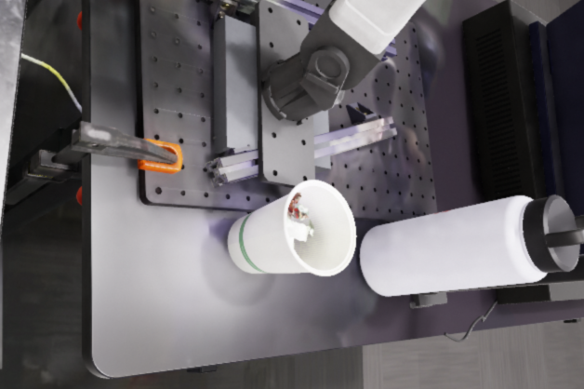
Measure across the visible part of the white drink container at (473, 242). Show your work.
Actual size ≈ 8.9 cm
Edge pixels: (483, 202), (491, 286)
Size in the image = √((491 - 483)² + (286 - 202)²) = 84 px
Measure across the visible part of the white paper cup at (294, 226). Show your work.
Actual size ≈ 12.5 cm
Edge pixels: (232, 224), (356, 229)
Size in the image = √((356 - 232)² + (229 - 224)²) = 124 px
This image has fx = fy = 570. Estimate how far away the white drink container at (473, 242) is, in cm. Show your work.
Depth = focal length · actual size / size in the image = 570 · 8.9 / 84 = 60.4 cm
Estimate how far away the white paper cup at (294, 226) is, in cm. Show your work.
Depth = focal length · actual size / size in the image = 570 · 12.5 / 124 = 57.5 cm
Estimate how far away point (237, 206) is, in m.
0.585
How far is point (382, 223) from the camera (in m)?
0.757
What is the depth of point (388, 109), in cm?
78.4
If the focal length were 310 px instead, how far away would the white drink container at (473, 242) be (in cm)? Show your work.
Depth = focal length · actual size / size in the image = 310 · 8.9 / 84 = 32.8 cm
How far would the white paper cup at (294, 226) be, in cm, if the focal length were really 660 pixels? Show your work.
Depth = focal length · actual size / size in the image = 660 · 12.5 / 124 = 66.5 cm
